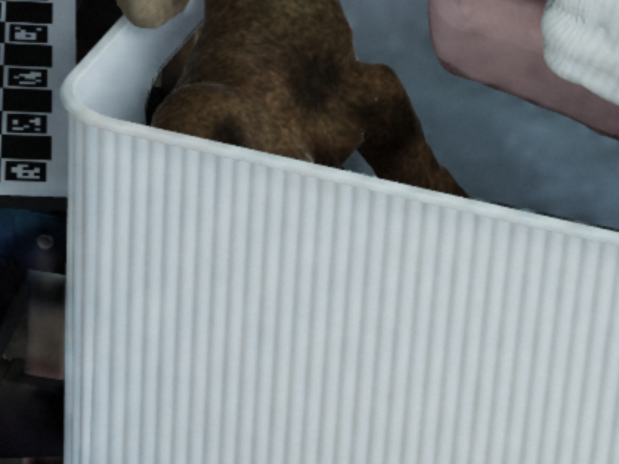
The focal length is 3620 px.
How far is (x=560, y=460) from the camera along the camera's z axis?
1276 millimetres

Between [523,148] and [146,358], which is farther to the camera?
[523,148]

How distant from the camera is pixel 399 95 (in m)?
1.353

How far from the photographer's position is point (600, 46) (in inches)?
48.99

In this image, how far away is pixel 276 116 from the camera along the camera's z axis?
51.27 inches

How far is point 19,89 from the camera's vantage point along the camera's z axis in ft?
4.870

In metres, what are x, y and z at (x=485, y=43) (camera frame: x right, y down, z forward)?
(0.068, -0.073, 1.405)

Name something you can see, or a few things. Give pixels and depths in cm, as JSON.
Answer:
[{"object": "brown plush animal", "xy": [256, 39], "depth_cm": 132.3}]

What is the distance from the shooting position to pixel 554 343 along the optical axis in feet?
4.111

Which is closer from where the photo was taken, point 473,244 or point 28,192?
point 473,244

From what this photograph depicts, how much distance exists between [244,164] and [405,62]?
29.5cm

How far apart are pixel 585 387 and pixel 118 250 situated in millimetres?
175

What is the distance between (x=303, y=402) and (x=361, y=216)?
0.085 metres

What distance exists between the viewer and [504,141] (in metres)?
1.543

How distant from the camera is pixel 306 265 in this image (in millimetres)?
1271

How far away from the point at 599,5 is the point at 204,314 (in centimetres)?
18.3

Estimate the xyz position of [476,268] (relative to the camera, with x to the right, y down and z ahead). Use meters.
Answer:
(0.058, 0.012, 1.248)

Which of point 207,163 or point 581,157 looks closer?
point 207,163
